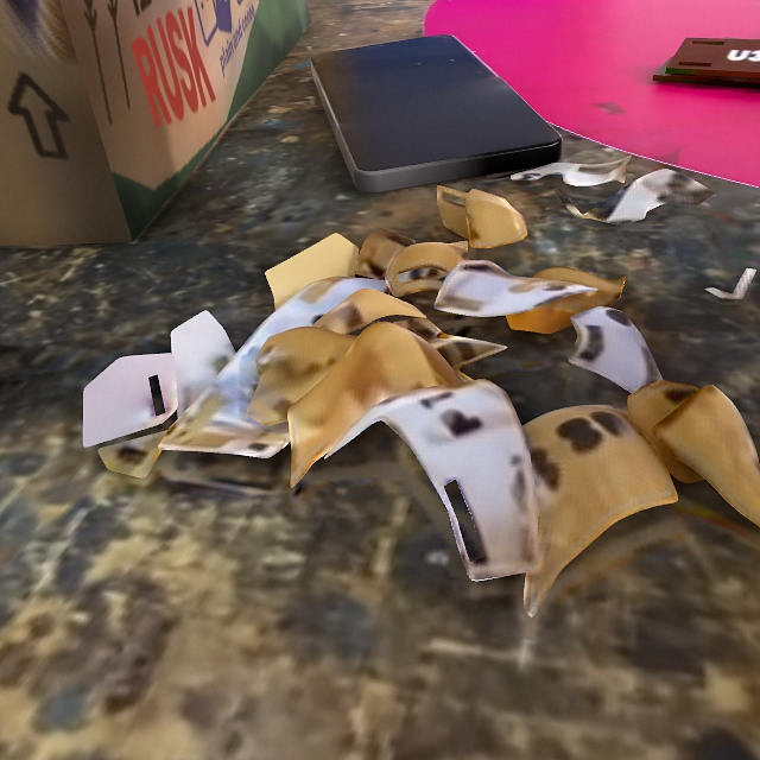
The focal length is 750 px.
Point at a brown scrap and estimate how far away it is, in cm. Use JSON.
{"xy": [381, 358], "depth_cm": 16.2}
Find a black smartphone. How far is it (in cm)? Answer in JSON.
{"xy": [422, 113], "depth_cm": 31.3}
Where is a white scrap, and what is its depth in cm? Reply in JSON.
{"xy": [602, 341], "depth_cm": 17.3}
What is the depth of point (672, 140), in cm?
29.2
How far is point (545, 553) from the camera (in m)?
0.137
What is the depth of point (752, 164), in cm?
26.9
